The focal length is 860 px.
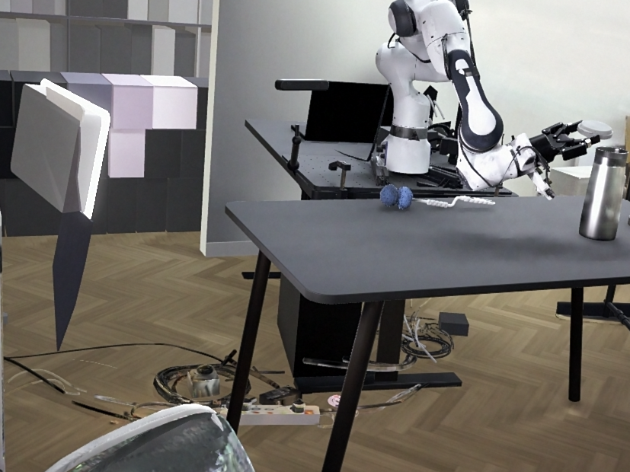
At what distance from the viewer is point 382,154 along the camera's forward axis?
8.753 feet

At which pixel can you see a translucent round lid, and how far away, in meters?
[589, 131], 2.076 meters

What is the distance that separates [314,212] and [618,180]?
0.77 metres

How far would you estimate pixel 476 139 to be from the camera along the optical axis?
6.603 feet

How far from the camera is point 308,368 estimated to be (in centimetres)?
285.6

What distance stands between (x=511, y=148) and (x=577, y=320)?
0.90 metres

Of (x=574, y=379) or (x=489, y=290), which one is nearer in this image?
(x=489, y=290)

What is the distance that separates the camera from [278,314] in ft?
10.68

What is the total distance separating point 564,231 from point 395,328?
0.74 m

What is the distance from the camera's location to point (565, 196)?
2.63 m

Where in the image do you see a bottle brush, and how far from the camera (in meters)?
[390,193], 2.283 meters

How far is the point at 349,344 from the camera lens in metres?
2.87

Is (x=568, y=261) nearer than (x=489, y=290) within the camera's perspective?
No

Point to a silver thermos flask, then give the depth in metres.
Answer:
(606,182), 2.130 metres

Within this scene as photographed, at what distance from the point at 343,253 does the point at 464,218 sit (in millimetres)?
505

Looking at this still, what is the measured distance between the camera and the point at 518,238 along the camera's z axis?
213.2 cm

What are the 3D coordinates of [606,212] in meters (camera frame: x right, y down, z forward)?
(0.736, -0.059, 2.146)

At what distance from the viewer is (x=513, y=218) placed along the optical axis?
232.3cm

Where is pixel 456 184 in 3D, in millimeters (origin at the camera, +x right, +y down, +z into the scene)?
(430, -156, 2582)

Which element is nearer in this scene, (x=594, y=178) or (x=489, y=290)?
(x=489, y=290)
